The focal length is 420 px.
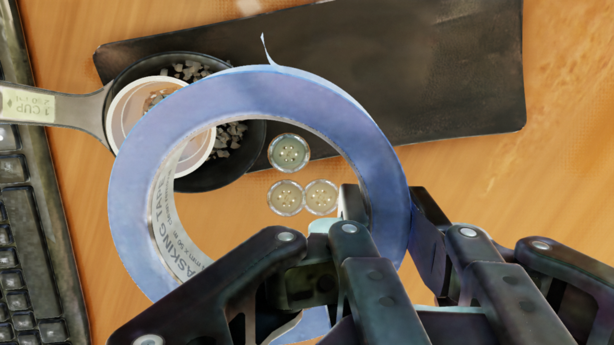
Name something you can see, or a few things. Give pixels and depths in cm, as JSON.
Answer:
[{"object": "blue tape roll", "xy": [164, 260], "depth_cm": 15.4}]

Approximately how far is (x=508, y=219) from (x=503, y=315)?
0.270 metres

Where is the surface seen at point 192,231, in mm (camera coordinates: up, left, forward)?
(-46, 89, 328)

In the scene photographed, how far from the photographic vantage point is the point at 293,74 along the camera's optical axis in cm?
13.2

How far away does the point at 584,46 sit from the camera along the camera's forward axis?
28.3 cm

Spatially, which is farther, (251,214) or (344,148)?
(251,214)

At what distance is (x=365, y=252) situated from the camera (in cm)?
10.8

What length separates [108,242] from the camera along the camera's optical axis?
331mm

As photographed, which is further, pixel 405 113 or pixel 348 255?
pixel 405 113

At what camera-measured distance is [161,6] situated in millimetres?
275

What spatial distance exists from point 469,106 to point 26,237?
329 mm

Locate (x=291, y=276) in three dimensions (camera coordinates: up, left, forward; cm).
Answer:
(-2.8, 0.4, 11.3)

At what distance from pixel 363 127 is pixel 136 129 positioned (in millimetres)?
74

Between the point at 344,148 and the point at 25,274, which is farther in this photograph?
the point at 25,274

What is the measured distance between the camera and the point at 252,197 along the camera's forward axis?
1.045 ft

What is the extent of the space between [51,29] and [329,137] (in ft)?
0.793

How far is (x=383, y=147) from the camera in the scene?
139 mm

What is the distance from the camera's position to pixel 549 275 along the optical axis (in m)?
0.110
